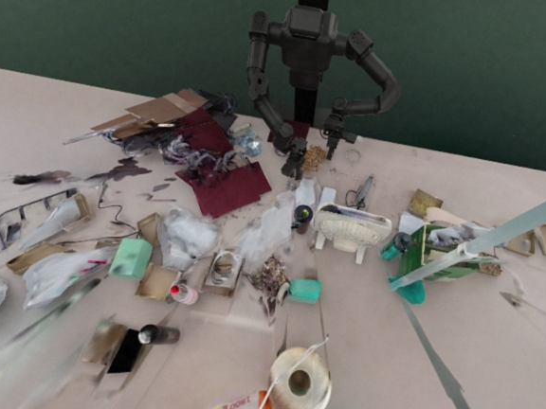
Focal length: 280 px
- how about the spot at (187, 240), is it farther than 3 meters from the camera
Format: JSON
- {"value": false}
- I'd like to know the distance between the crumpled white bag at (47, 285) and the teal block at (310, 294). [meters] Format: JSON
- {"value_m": 1.07}
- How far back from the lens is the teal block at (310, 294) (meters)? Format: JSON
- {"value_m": 1.12}
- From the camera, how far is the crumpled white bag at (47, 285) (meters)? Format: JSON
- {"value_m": 1.24}
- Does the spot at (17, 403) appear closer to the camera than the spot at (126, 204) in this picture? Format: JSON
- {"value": true}
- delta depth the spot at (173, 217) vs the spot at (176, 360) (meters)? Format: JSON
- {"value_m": 0.24}
